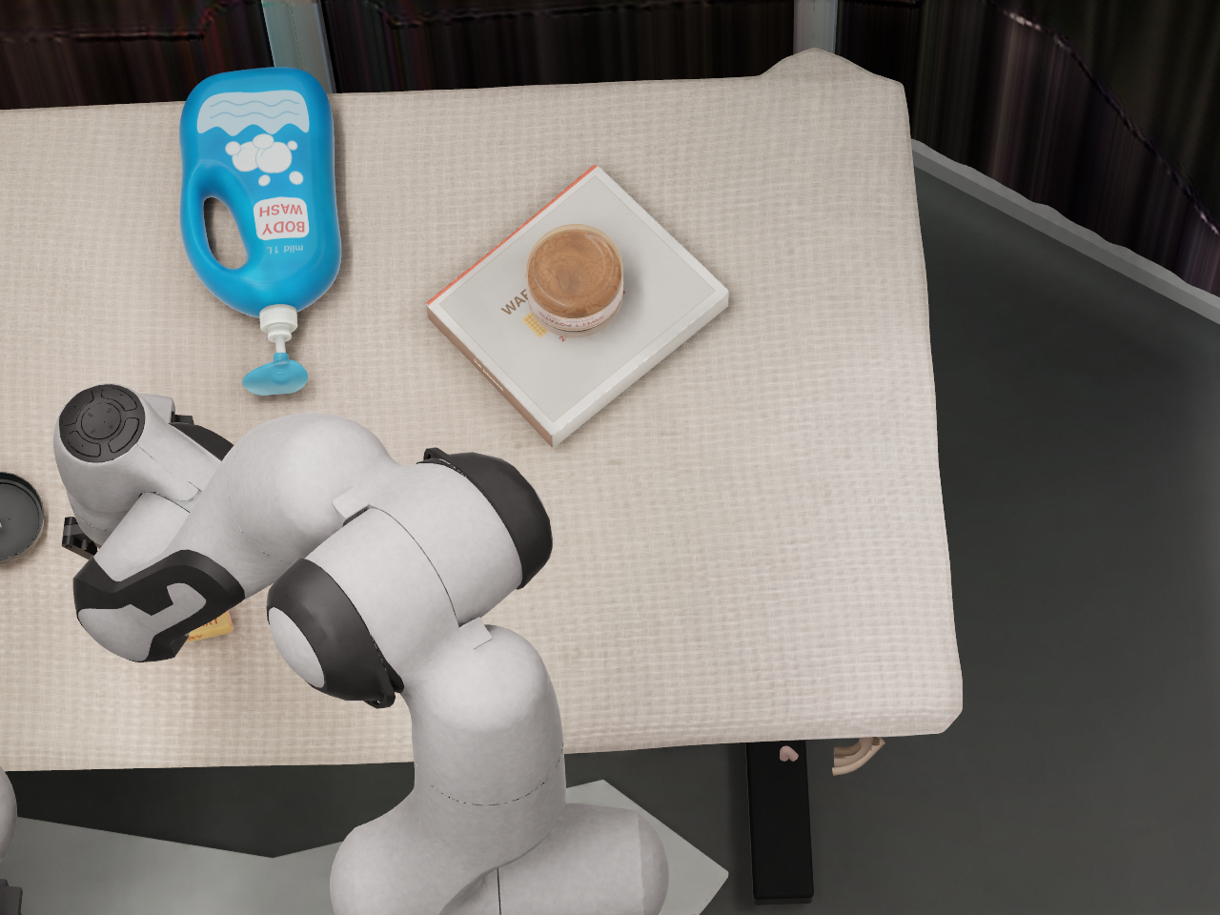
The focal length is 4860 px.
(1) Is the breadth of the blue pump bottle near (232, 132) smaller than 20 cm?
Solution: Yep
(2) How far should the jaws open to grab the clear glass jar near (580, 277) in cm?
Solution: About 8 cm
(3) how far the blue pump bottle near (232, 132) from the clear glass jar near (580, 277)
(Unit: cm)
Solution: About 34 cm
